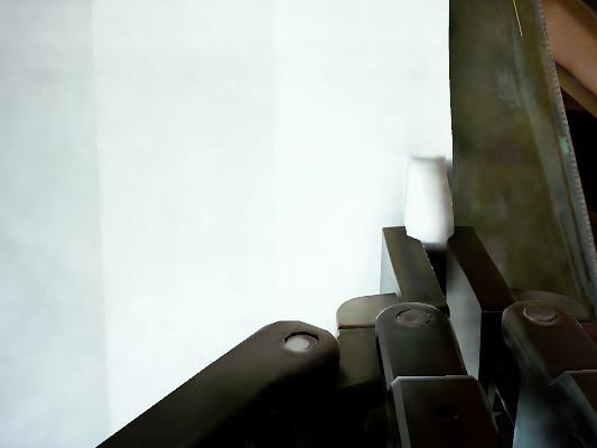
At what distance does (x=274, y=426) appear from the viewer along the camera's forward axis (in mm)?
129

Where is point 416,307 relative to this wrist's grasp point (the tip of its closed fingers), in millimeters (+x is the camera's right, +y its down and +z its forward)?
(-8, 4, -44)

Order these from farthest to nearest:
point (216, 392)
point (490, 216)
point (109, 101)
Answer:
point (490, 216) > point (109, 101) > point (216, 392)

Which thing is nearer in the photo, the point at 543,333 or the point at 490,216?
the point at 543,333

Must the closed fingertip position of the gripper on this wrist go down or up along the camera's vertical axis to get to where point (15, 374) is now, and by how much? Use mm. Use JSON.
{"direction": "down", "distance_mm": 25}

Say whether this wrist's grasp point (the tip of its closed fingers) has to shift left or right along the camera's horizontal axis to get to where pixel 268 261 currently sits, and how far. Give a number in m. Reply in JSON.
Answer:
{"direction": "left", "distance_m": 0.034}

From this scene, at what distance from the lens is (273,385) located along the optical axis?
0.111 m

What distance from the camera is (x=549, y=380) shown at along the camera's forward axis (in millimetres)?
111

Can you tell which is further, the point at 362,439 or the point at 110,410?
the point at 110,410

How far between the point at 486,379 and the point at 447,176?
48 millimetres

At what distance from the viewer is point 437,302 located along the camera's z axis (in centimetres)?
13.7

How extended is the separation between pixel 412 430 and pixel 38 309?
4.57 inches

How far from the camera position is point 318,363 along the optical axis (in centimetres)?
11.6

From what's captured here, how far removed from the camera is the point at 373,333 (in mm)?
134

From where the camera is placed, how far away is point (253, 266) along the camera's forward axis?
0.183 meters

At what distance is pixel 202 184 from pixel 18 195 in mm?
40

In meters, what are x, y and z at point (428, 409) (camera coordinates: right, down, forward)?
(0.016, 0.023, 0.098)

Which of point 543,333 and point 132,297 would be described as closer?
point 543,333

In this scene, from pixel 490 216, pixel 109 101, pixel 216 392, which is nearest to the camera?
pixel 216 392

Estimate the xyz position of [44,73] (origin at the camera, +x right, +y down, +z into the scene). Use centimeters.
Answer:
(-5.5, -3.3, 17.7)

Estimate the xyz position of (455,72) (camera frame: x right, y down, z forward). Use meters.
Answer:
(0.038, -0.036, 0.194)

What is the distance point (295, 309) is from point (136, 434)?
0.084m

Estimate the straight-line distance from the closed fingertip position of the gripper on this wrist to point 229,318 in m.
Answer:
0.046

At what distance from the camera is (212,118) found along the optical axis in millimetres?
179

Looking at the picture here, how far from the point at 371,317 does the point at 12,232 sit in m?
0.089

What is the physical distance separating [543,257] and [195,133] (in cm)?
9.4

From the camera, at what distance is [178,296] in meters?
0.185
